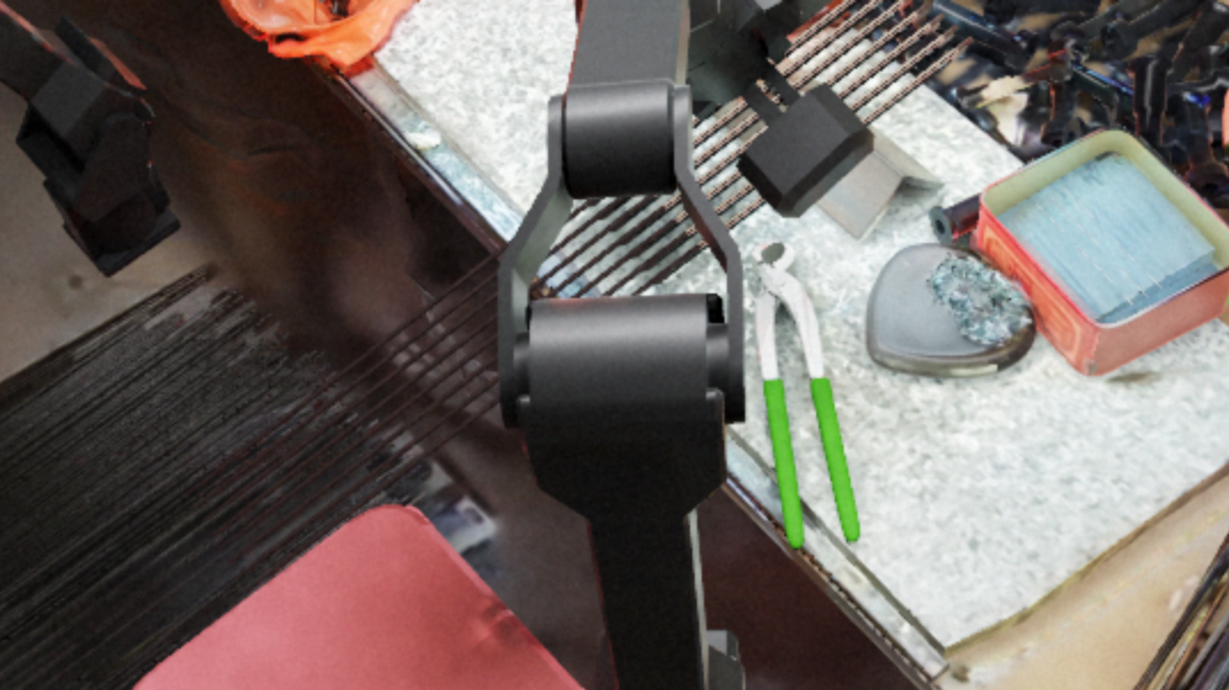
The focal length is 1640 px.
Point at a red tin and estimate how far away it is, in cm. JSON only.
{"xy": [1195, 299], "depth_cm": 92.3}
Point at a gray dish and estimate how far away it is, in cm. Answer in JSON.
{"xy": [902, 347], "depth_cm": 96.5}
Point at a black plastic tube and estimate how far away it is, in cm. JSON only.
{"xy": [1200, 136], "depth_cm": 98.6}
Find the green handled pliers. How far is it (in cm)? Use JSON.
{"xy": [762, 257], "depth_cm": 101.9}
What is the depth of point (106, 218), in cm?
110.6
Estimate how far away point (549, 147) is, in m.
0.57
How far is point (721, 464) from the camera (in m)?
0.56
